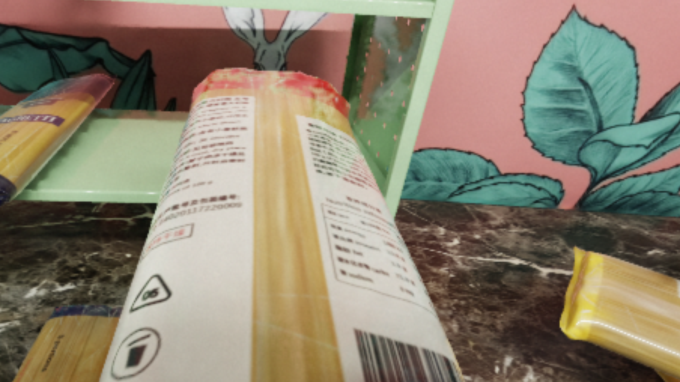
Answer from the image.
<question>What's the distance from my viewpoint to the point at (399, 274)?</question>
<answer>About 10.4 cm.</answer>
<question>What's the z-distance of the point at (18, 256) from the camera?</question>
<answer>About 40.0 cm.</answer>
<question>How much extra depth does the point at (671, 346) have over the point at (331, 158)?</question>
<answer>About 15.1 cm.</answer>
<question>Tell which is farther away: the point at (598, 349) or the point at (244, 101).</question>
<answer>The point at (598, 349).</answer>
<question>quick q: the point at (282, 100) under 30 cm from the cam?</question>
<answer>Yes.</answer>
<question>how far between the point at (671, 346) and the point at (331, 158)</question>
<answer>About 26.6 cm.</answer>
